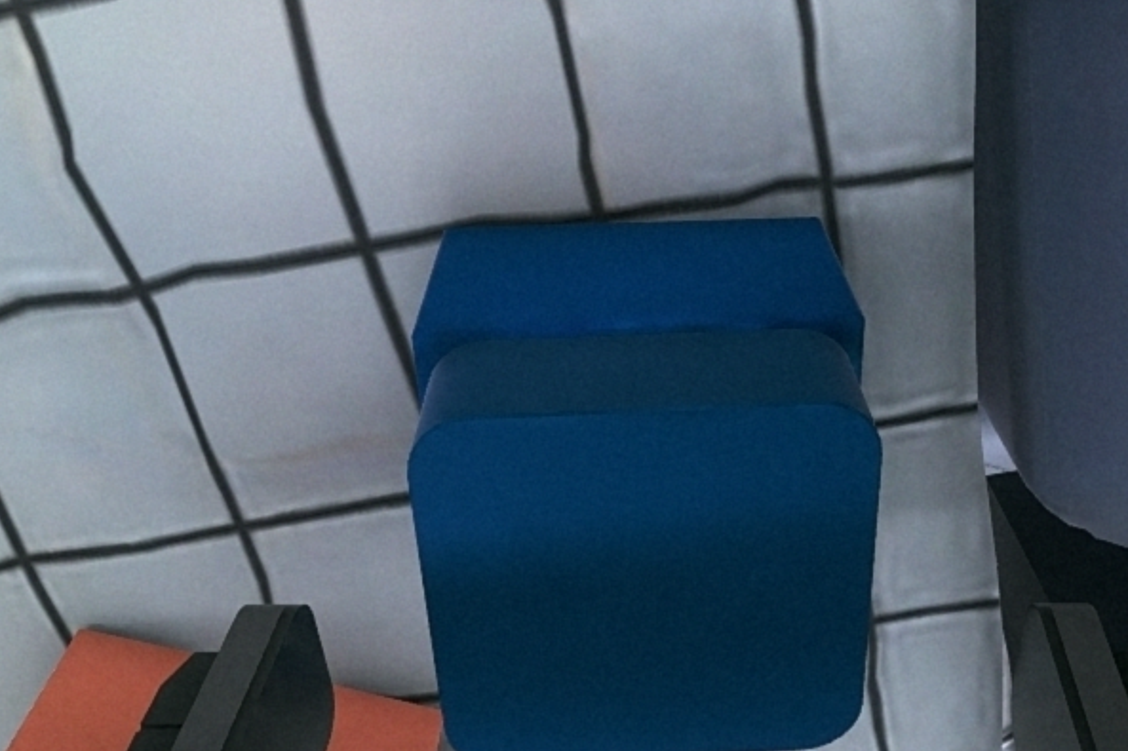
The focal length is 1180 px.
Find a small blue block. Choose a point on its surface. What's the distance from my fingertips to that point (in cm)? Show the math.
Where the fingertips would meet: pixel (673, 619), depth ≈ 15.0 cm
Small blue block: pixel (577, 588), depth ≈ 15.3 cm
Forward = object depth - fingertip depth = 15.3 - 15.0 = 0.3 cm
Right of the fingertips ≈ -1.3 cm
Down from the fingertips ≈ -0.3 cm
Straight-line distance = sqrt(forward^2 + right^2 + down^2) = sqrt(0.3^2 + (-1.3)^2 + (-0.3)^2) = 1.4 cm
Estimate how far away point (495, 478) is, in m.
0.144
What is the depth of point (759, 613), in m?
0.158
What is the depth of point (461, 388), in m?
0.146
